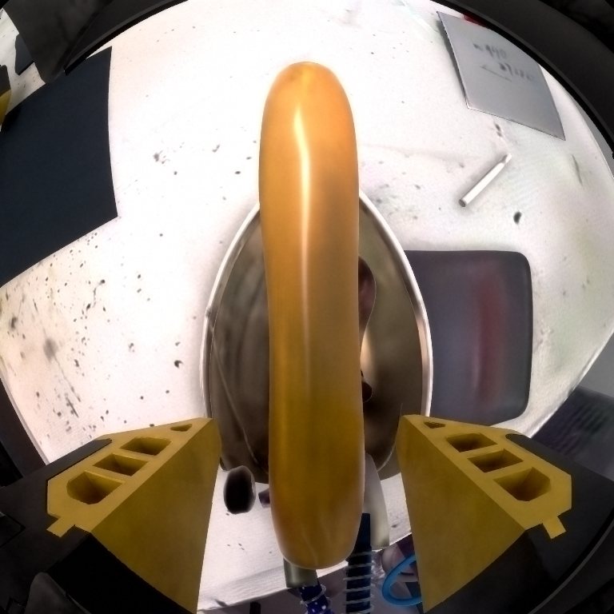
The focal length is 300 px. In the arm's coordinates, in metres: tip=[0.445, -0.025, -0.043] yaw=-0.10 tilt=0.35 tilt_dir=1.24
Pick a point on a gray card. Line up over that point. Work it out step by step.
Gray card: pixel (482, 62)
Spot straight below the gripper: (305, 422)
Gap right in the image ≈ 0.189 m
Gap up in the image ≈ 0.285 m
Image right, in the arm's axes = (cos(yaw), sin(yaw)) = (cos(-0.10), sin(-0.10)) = (0.995, -0.100)
Image up, in the arm's axes = (-sin(yaw), cos(yaw)) = (0.100, 0.995)
Move = gap right × image right + gap up × image up = 0.189 × (0.995, -0.100) + 0.285 × (0.100, 0.995) = (0.217, 0.265) m
New position = tip + move = (0.445, -0.025) + (0.217, 0.265) = (0.662, 0.240) m
Distance to move = √(0.217² + 0.265²) = 0.343 m
Lined up already (within 0.02 m)? 0.343 ≥ 0.02, so no
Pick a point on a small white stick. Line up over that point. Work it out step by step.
Small white stick: pixel (483, 180)
Spot straight below the gripper: (305, 422)
Gap right in the image ≈ 0.149 m
Gap up in the image ≈ 0.138 m
Image right, in the arm's axes = (cos(yaw), sin(yaw)) = (cos(-0.10), sin(-0.10)) = (0.995, -0.100)
Image up, in the arm's axes = (-sin(yaw), cos(yaw)) = (0.100, 0.995)
Move = gap right × image right + gap up × image up = 0.149 × (0.995, -0.100) + 0.138 × (0.100, 0.995) = (0.162, 0.122) m
New position = tip + move = (0.445, -0.025) + (0.162, 0.122) = (0.607, 0.097) m
Distance to move = √(0.162² + 0.122²) = 0.203 m
Lined up already (within 0.02 m)? 0.203 ≥ 0.02, so no
